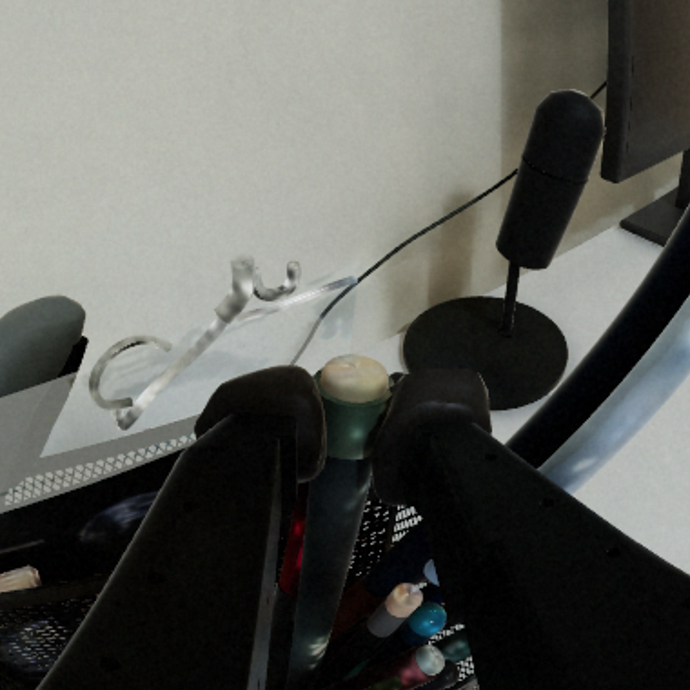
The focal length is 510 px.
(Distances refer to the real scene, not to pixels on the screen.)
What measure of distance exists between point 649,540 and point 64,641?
0.25 metres

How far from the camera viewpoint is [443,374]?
69 mm

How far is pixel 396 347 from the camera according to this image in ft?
1.19

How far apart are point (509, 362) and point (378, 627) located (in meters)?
0.24

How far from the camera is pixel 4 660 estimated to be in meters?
0.11

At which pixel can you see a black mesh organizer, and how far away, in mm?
[19, 681], 115 mm

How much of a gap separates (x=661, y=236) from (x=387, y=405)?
0.48 metres

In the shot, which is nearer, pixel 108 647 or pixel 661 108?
pixel 108 647

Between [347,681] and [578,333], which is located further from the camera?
[578,333]

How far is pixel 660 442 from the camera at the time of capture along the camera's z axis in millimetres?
267

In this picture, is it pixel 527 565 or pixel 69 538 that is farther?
pixel 69 538

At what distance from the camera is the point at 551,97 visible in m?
0.24

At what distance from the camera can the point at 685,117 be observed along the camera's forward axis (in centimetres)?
30.8

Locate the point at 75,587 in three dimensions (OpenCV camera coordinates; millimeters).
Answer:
(-59, 61, 100)

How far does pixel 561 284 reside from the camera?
0.41 metres

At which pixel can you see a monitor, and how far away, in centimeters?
[674,19], 24.8 centimeters

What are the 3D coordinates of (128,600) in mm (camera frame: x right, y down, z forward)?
(-17, 23, 38)

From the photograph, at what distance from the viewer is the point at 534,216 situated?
0.918 ft

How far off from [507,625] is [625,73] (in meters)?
0.31
